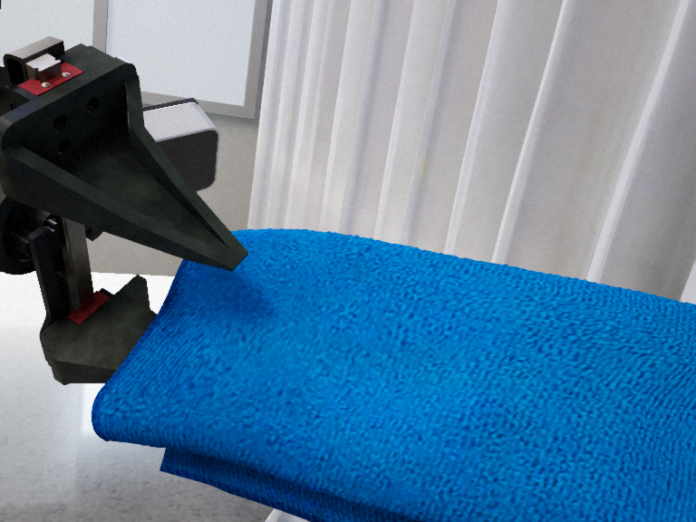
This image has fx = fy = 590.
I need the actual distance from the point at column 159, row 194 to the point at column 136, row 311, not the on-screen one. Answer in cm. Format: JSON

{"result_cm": 10.2}

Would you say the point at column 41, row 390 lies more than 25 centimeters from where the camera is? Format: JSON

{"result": true}

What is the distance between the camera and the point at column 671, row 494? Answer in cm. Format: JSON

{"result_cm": 18.6}

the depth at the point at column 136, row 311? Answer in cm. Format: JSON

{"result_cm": 29.9}

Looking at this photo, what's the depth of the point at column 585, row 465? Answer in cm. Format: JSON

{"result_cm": 19.1}

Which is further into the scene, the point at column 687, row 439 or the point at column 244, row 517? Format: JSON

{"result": "point at column 244, row 517"}

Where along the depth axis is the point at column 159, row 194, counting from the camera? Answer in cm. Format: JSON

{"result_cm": 21.9}

